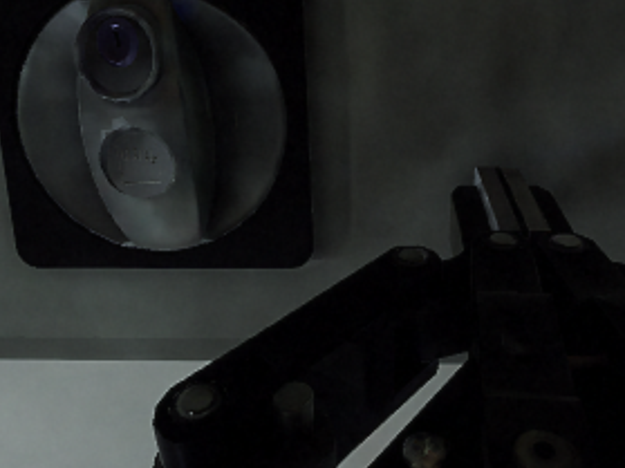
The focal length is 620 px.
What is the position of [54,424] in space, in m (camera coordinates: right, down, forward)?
(-0.243, 0.174, 0.657)

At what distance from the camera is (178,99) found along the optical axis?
0.154 metres

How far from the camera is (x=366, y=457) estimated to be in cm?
64.6

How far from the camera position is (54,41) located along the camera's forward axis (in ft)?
0.542

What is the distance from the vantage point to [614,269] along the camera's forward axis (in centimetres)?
11.1

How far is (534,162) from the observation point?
163 mm

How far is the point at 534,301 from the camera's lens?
3.80 inches

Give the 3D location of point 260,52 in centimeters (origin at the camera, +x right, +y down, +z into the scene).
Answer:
(-1.3, -4.9, 15.9)

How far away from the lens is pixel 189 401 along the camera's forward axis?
0.088 meters

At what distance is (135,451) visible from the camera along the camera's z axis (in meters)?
0.677

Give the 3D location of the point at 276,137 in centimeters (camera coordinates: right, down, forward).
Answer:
(-0.9, -2.7, 16.8)

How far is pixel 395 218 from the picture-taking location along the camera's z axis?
0.574 feet
